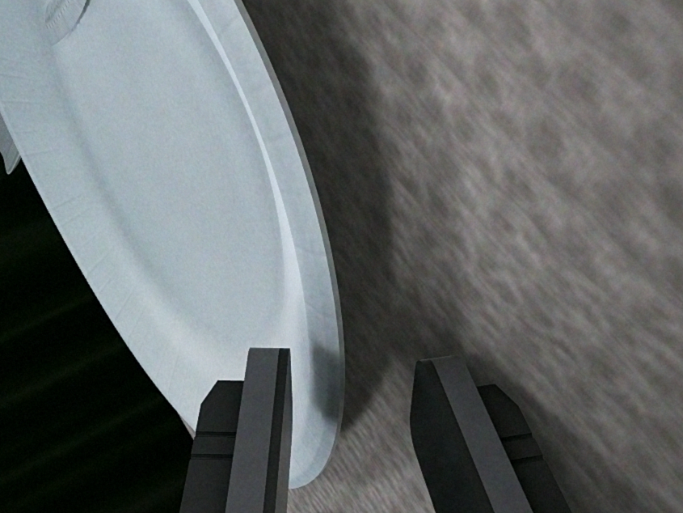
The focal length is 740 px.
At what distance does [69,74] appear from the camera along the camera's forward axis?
0.681 ft

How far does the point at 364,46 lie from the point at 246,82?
0.021 m

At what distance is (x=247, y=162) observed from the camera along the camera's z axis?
0.146 m

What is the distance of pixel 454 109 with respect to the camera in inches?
4.13

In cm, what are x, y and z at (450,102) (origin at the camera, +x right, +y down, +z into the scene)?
(1.5, -2.2, 10.5)

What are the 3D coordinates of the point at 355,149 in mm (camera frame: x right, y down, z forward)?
(2, -19, 129)

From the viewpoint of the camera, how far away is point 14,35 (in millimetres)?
212

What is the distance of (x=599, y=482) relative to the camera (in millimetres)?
112

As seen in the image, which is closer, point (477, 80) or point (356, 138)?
point (477, 80)

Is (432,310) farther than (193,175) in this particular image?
No

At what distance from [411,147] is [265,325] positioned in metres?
0.076

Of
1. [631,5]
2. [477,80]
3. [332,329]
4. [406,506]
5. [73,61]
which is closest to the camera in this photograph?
[631,5]

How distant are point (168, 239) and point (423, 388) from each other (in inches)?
4.30

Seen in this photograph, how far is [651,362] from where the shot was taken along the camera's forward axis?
9.4 centimetres

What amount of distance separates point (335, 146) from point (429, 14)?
37 mm

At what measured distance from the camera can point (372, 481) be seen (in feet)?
0.584

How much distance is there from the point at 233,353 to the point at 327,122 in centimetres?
9.3

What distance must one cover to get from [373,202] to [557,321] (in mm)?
40

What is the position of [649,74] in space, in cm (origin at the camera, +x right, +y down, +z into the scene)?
(3.3, -1.9, 7.9)

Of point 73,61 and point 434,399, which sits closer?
point 434,399

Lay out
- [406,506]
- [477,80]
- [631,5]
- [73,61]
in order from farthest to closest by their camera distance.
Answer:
1. [73,61]
2. [406,506]
3. [477,80]
4. [631,5]

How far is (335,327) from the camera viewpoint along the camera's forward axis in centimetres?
11.9

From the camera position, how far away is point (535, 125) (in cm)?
9.4
